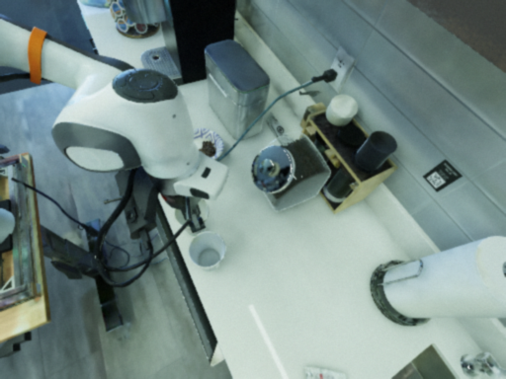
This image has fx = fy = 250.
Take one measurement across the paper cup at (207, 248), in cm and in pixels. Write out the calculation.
Physical size ~ 8.8 cm
Edges: (193, 263), (220, 236)
Size in pixels = sqrt((220 - 193)**2 + (263 - 236)**2) = 38 px
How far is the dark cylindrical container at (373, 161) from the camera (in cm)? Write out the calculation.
Physical size ~ 6.6 cm
Edges: (364, 142), (383, 161)
Size in pixels = sqrt((383 - 364)**2 + (161 - 142)**2) = 27 px
Depth = focal length * physical size / size in pixels = 250 * 6.6 / 27 = 61.1 cm
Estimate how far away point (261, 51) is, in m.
1.06
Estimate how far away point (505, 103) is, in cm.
44.7
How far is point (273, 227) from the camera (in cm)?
77.1
